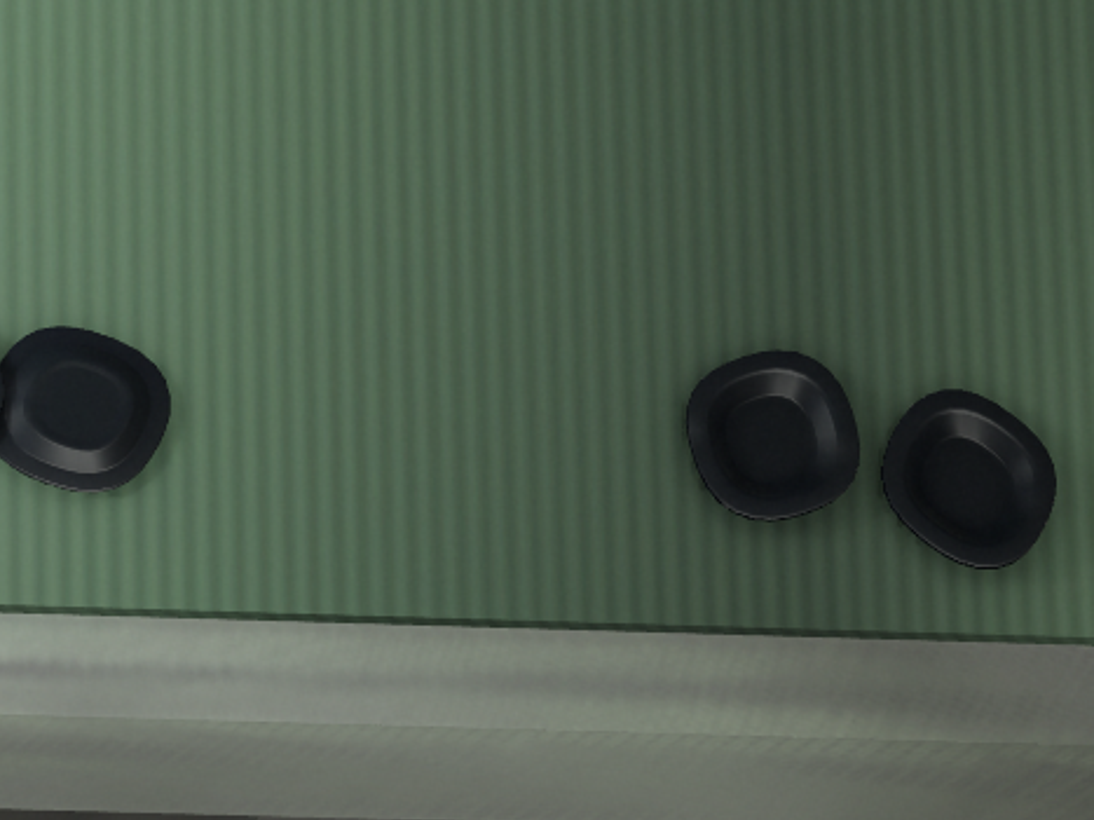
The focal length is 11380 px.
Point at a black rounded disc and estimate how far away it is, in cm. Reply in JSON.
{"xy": [1008, 479], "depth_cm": 401.9}
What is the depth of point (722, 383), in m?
4.010
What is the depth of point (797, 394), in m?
4.018
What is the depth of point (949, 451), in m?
4.020
